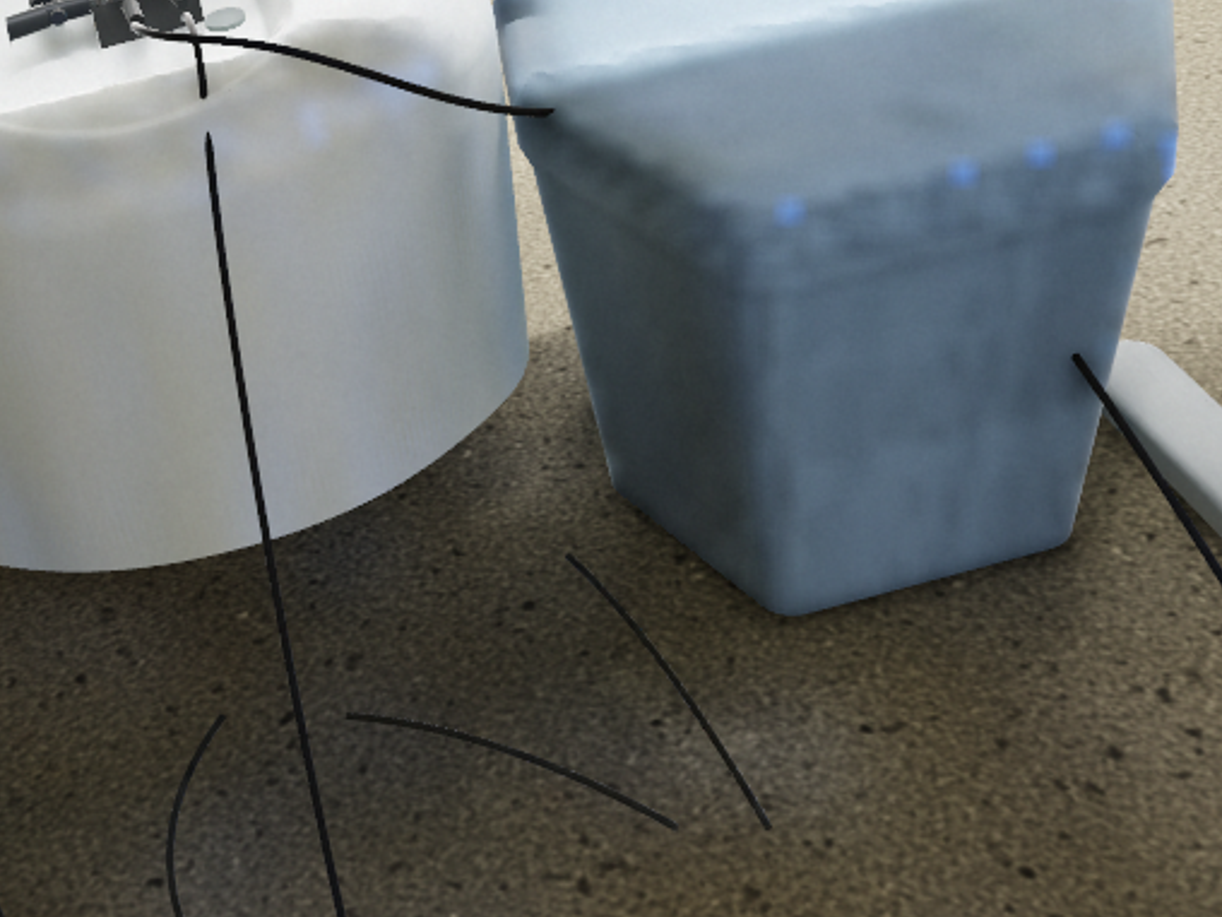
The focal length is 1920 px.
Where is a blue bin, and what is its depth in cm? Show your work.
Pixel: (876, 412)
Opposite edges: (570, 316), (1173, 169)
Size in the image = √((1173 - 570)² + (316 - 169)²) = 621 px
Actual size ≈ 41.7 cm
Distance = focal length · actual size / size in the image = 1920 · 41.7 / 621 = 128.9 cm
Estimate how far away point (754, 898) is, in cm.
117.0
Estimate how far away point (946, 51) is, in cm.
127.8
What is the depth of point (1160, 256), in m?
1.654
